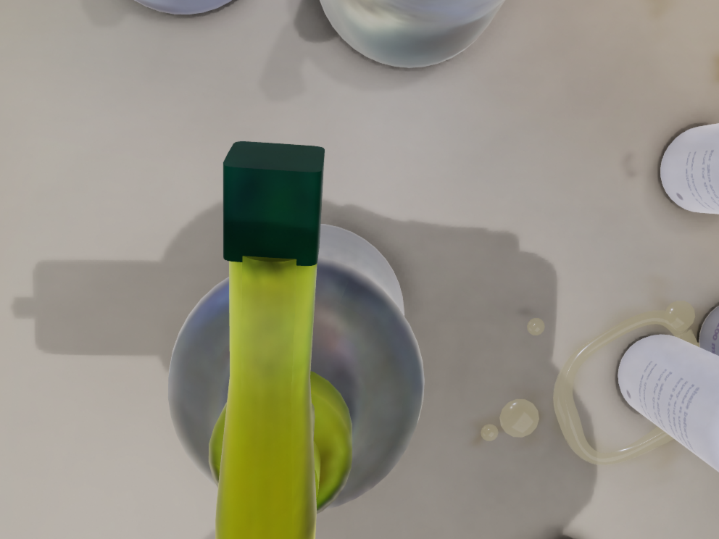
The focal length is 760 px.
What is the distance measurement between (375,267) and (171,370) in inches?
3.91

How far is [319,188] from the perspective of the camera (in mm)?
104

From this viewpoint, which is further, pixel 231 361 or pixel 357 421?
pixel 357 421

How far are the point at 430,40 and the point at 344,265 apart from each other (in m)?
0.097

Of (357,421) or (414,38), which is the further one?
(414,38)

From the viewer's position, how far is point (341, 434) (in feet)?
0.539

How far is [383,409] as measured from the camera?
19.9cm

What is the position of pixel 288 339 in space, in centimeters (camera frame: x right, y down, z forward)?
(-1.1, 1.0, 11.3)

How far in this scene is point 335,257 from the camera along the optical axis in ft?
0.808

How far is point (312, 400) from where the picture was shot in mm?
163

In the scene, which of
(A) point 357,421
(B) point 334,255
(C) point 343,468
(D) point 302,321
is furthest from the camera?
(B) point 334,255

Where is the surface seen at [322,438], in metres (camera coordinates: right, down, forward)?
(-0.008, 0.036, 0.162)

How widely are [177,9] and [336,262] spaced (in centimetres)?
14.5

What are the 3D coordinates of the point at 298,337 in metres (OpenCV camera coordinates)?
(-0.009, 0.010, 0.114)

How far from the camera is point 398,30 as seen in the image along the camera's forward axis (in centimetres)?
25.7

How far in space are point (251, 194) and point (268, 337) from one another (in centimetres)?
2.2

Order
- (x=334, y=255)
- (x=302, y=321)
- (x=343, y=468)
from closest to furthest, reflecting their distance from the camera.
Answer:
(x=302, y=321) → (x=343, y=468) → (x=334, y=255)

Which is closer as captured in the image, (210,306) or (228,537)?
(228,537)

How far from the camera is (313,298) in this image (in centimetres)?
11.6

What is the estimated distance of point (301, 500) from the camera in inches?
4.97

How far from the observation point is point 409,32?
25.6 centimetres

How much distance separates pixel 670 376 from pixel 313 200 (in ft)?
0.753
